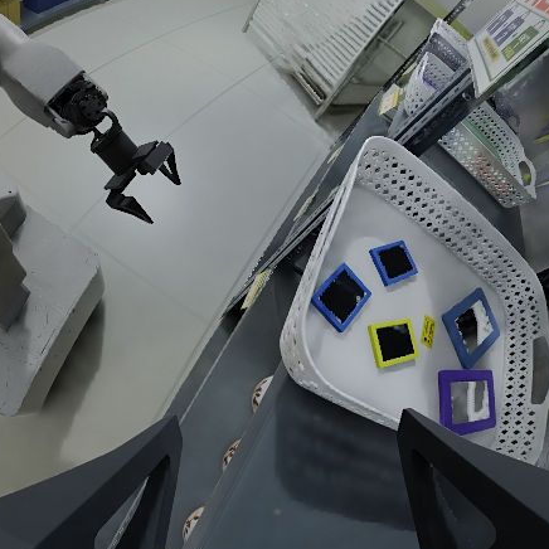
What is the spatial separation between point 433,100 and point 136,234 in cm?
103.3

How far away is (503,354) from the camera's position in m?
0.367

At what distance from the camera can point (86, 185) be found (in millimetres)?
1091

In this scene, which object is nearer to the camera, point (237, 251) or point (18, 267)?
point (18, 267)

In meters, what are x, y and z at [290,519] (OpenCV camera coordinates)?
(0.009, 0.187, 0.206)

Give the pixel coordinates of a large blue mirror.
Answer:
[469,336]

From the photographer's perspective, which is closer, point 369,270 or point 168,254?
point 369,270

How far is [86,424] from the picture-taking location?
829mm

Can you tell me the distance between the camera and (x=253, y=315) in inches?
26.72

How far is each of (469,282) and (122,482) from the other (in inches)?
17.21

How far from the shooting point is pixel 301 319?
0.196m

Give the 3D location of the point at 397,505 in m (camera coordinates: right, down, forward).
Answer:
(0.110, 0.213, 0.240)

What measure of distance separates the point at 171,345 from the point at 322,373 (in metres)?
0.868

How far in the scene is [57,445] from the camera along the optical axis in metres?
0.766

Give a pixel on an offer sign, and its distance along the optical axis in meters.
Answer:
[492,57], 0.230 meters

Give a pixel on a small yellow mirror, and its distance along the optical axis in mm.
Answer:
[384, 339], 290 mm

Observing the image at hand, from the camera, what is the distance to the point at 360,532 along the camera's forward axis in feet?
0.719

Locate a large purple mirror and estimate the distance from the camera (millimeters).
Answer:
(462, 397), 305 millimeters

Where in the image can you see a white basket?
[369, 220]

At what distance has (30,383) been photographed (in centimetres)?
61.6

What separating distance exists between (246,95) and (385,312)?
5.410 ft

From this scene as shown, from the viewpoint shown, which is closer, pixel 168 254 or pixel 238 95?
pixel 168 254
